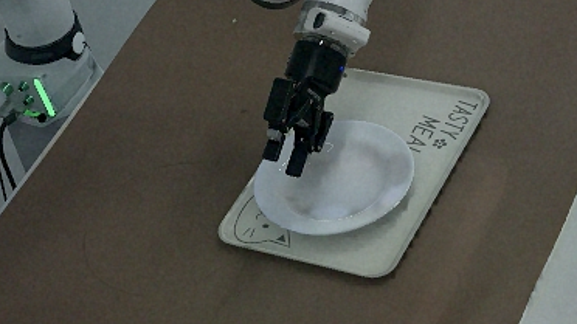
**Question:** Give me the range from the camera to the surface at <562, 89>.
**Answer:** 2.39 m.

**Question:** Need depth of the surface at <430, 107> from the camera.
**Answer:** 2.41 m.

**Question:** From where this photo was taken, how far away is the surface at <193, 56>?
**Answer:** 2.61 m.

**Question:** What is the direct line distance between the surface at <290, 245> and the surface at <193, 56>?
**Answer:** 0.47 m.

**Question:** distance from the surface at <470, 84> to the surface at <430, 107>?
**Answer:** 0.08 m.

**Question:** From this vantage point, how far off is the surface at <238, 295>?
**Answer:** 2.22 m.

